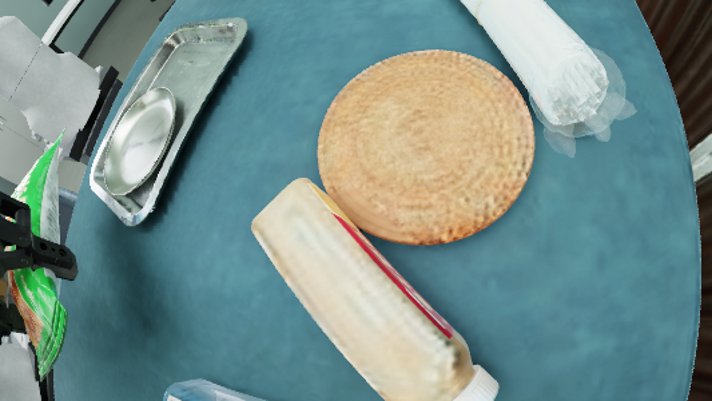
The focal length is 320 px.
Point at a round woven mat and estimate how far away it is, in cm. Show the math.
Pixel: (442, 151)
Opposite edges: (318, 147), (534, 147)
Span in the image = 534 - 318 = 216 px
Actual span ≈ 15.1 cm
Depth = focal length × actual span / span in the image = 320 × 15.1 / 216 = 22.4 cm
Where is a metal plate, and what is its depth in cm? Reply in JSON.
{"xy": [144, 132], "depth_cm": 28.8}
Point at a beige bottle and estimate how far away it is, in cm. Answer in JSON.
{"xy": [351, 293], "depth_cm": 14.2}
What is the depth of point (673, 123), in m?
0.18
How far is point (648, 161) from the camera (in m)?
0.18
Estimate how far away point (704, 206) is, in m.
0.25
